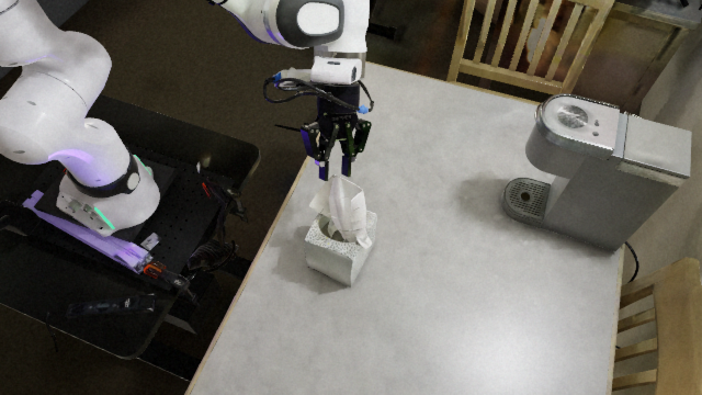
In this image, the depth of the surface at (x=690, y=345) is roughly eighty-nine centimetres.
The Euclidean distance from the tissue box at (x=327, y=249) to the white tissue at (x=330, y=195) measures ten centimetres.
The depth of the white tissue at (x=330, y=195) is ninety-seven centimetres.
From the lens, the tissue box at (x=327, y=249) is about ninety-eight centimetres away.
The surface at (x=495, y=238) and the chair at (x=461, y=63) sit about eighty-four centimetres from each other.
